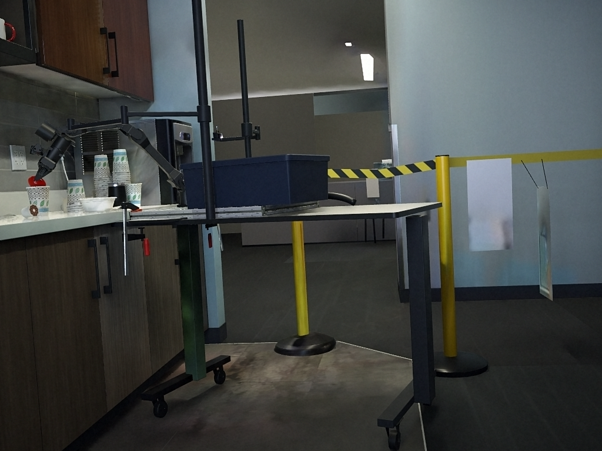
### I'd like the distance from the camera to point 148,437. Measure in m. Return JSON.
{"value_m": 2.39}

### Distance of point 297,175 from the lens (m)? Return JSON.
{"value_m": 2.23}

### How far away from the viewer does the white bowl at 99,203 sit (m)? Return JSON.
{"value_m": 2.59}

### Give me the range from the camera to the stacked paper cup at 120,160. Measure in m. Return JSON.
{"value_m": 3.15}

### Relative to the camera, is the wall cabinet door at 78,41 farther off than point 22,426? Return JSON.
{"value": true}

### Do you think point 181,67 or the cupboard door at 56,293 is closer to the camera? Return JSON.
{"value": "cupboard door at 56,293"}

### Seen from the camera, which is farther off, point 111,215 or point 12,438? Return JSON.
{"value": "point 111,215"}

